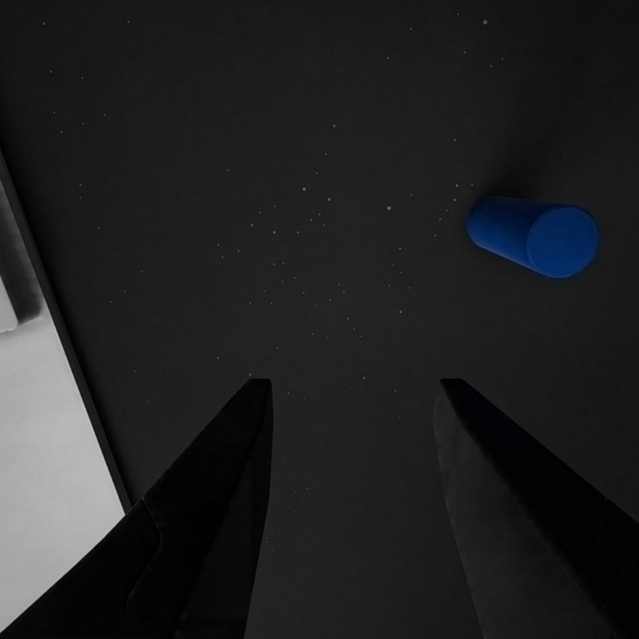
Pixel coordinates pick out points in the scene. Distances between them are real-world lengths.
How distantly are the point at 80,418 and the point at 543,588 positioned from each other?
0.156 m

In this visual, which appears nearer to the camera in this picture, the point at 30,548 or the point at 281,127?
the point at 281,127

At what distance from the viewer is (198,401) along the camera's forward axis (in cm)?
18.1

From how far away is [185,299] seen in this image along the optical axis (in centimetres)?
17.2

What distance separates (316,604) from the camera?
0.669ft

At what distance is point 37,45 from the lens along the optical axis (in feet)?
0.500

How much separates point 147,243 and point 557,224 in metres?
0.117

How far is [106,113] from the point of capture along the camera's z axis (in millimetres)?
157

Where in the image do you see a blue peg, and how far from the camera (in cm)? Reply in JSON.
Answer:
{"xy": [510, 227], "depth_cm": 13.0}

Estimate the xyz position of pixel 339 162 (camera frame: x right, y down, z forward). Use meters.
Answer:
(0.006, -0.047, 0.162)

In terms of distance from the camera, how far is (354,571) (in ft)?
0.657

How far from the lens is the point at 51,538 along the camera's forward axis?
0.616 ft

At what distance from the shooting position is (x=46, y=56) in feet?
0.503

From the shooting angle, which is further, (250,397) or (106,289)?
(106,289)

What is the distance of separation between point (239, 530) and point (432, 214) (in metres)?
0.122

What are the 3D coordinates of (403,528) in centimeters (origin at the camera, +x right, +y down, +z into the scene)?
(3.1, 7.7, 19.6)

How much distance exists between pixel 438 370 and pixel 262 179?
84 millimetres

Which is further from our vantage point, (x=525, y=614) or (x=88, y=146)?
(x=88, y=146)
